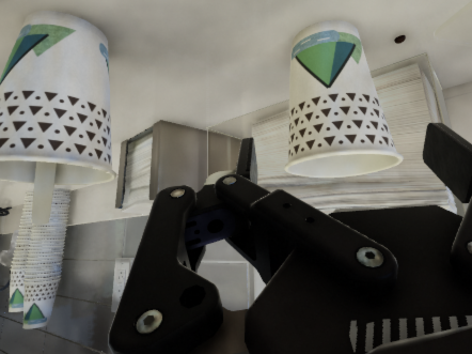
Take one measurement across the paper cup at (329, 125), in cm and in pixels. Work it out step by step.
Real span ~ 13.1 cm
Endpoints: (297, 34), (348, 176)
Span in pixels = sqrt((348 - 297)**2 + (176 - 34)**2) = 151 px
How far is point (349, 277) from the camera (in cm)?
6.9
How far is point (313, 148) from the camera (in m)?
0.209
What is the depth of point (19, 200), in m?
1.130
